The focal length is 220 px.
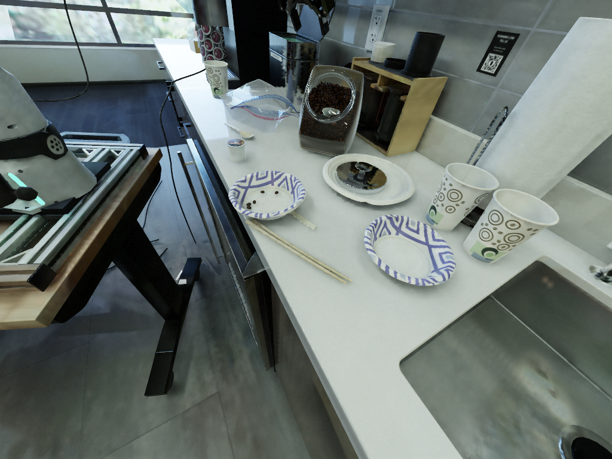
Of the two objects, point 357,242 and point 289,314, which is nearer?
point 289,314

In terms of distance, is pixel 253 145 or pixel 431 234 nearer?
pixel 431 234

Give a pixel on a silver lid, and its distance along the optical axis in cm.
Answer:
(363, 177), 54.5 cm

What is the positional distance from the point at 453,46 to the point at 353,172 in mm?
415

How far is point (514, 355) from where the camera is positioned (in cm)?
46.6

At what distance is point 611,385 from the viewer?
420 millimetres

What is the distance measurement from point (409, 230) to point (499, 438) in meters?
0.37

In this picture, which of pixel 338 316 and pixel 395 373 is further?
pixel 338 316

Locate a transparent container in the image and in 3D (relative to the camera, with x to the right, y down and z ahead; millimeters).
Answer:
(317, 135), at (30, -243, 582)

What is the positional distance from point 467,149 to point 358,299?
1.750 feet

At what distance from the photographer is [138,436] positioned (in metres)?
0.82

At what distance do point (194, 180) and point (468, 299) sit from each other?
6.773 ft

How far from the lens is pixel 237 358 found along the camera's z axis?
1.02 meters

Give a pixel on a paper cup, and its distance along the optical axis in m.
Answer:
[216, 72], 0.829 m

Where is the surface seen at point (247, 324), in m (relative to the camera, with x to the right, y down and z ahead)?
(-0.297, 0.482, 1.132)

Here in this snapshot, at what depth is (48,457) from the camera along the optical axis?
2.522 feet

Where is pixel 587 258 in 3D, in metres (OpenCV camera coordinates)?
(0.560, 0.058, 0.446)

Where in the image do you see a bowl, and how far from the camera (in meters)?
[257,181], 0.492 meters

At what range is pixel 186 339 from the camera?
106.2 centimetres

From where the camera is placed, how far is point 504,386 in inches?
16.75

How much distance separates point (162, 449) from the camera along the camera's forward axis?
0.81 m
